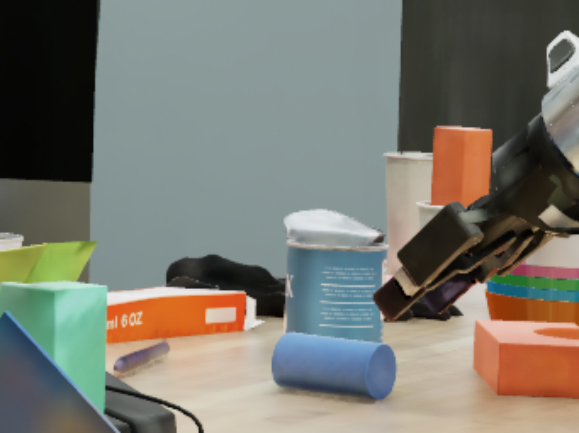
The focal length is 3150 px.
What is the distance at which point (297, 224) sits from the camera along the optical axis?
2.36 metres

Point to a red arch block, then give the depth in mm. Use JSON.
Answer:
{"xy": [513, 347], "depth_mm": 2185}

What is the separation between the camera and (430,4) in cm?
339.9

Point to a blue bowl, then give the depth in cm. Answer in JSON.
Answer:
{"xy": [552, 292], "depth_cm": 237.7}

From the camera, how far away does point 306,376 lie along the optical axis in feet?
7.02

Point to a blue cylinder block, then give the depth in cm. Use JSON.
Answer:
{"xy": [335, 372], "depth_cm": 212.5}

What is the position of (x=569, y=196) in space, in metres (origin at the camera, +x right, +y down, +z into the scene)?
(0.180, -0.013, 2.020)

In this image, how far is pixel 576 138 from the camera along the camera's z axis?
6.559ft

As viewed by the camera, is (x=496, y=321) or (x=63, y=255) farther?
(x=496, y=321)

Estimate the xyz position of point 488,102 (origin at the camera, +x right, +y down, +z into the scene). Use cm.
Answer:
(21.4, -12.2, 338.4)

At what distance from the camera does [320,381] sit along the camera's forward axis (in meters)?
2.13

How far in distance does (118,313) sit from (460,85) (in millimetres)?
1080

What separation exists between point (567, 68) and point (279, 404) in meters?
0.29

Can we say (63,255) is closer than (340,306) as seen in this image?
Yes

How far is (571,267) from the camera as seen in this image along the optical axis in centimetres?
240.0

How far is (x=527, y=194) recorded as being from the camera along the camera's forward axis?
2.03 meters

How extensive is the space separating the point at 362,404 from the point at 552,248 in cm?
34.9

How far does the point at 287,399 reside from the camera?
2.11m

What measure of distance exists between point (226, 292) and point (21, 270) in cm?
99.5
